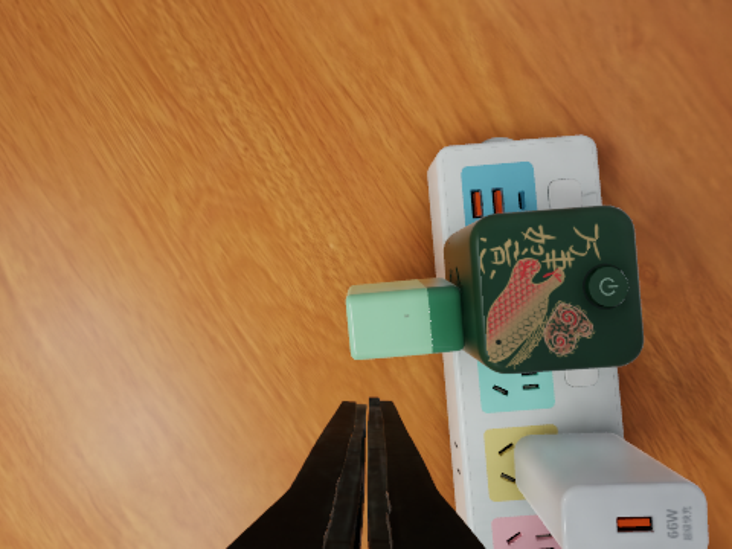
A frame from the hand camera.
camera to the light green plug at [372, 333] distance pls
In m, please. 0.171
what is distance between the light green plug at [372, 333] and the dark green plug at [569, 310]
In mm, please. 70
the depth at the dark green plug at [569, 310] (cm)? 15.2
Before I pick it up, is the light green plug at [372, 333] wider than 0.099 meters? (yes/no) No
